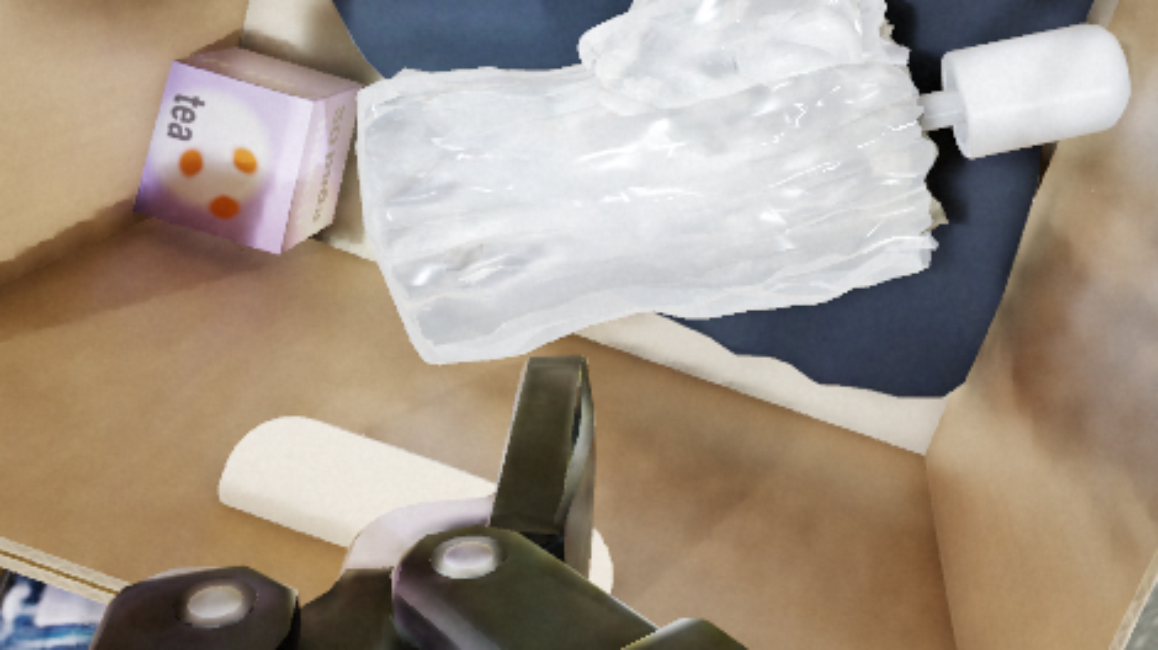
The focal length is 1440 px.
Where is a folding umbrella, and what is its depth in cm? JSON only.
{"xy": [506, 193], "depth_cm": 44.9}
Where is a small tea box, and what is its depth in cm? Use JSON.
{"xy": [274, 153], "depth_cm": 50.3}
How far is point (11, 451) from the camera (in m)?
0.354
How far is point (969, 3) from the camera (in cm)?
49.6
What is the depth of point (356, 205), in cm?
56.4
